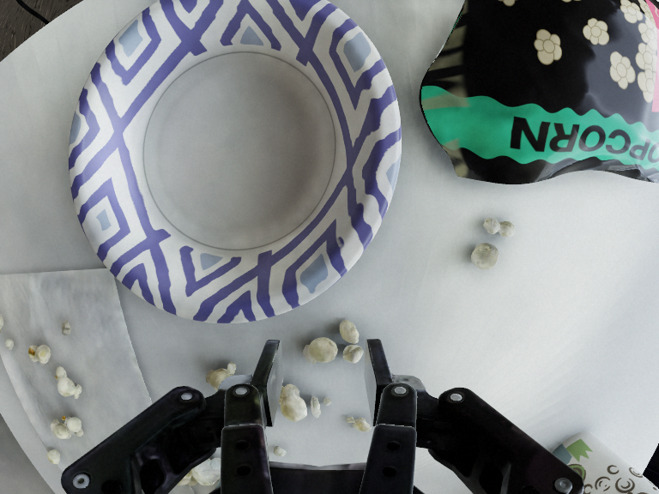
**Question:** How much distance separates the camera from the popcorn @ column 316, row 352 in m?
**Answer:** 0.156m

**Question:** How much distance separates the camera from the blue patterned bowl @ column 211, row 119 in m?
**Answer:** 0.145m

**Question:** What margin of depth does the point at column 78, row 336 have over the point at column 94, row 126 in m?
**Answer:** 0.053m

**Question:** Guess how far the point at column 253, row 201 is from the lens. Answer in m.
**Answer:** 0.153m

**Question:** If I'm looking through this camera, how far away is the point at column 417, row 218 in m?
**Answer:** 0.155m

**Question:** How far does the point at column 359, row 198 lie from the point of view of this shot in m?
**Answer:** 0.120m

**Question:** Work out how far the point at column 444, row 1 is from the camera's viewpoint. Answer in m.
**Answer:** 0.131m

